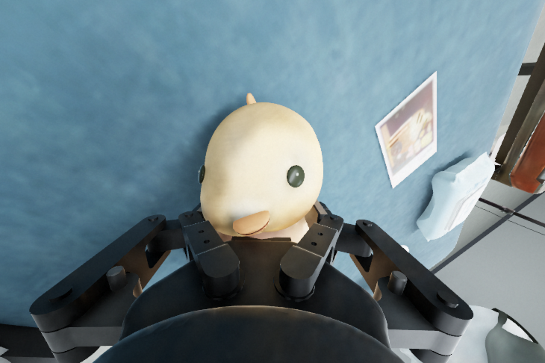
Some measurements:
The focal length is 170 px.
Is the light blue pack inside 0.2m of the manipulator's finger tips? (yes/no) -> No.
